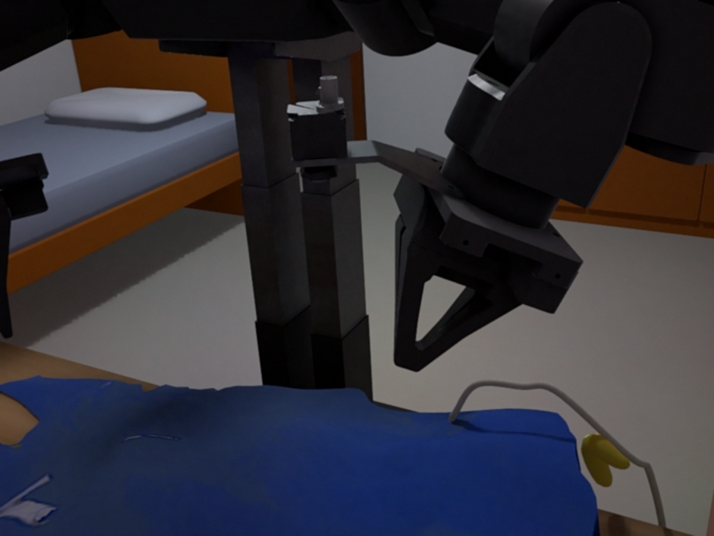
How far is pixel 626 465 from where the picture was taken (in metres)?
0.471

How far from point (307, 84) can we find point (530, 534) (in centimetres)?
61.5

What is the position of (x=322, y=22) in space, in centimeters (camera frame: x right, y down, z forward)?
(-3.4, -24.3, 74.6)

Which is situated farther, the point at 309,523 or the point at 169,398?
the point at 169,398

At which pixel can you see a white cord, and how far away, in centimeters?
[597,463], 48.8 centimeters

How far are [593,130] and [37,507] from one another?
420mm

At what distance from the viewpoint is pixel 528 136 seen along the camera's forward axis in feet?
1.021

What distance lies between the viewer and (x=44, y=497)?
1.684 ft

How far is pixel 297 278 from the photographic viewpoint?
1.079 metres

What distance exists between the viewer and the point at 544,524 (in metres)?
0.434

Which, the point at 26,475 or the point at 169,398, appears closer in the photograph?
the point at 26,475

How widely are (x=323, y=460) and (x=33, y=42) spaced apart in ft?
1.898

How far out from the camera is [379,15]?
2.220 ft

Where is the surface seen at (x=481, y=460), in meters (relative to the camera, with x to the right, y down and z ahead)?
(0.079, 0.121, 0.475)

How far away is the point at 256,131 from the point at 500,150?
682 mm

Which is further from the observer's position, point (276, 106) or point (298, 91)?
point (276, 106)

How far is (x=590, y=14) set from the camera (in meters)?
0.293

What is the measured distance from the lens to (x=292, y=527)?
42.6 cm
